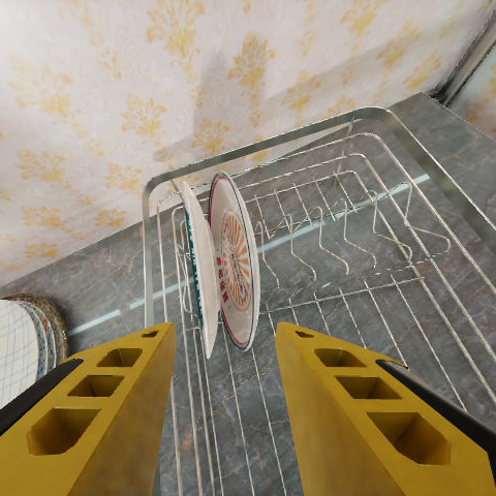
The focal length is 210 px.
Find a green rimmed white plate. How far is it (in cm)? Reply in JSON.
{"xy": [209, 316], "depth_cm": 15.1}
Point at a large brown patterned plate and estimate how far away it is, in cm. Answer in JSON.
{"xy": [60, 332], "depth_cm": 32.8}
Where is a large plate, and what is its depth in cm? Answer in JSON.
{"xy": [50, 330], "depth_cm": 32.5}
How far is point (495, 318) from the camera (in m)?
0.23
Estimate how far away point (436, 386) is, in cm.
22.2
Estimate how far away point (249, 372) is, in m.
0.27
